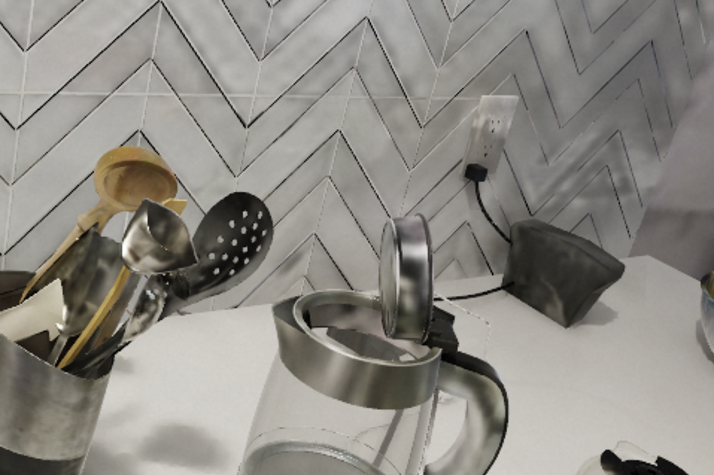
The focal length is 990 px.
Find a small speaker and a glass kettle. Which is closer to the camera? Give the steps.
Small speaker: at (585, 270), depth ≈ 143.0 cm
Glass kettle: at (388, 349), depth ≈ 89.6 cm
Compare the depths: 89.6 < 143.0
Closer to the camera: glass kettle
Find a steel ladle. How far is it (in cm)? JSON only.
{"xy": [145, 253], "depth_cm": 76.8}
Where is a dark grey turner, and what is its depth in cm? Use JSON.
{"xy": [69, 255], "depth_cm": 90.0}
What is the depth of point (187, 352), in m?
1.199
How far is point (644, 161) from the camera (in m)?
1.698
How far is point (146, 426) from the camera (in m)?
1.041
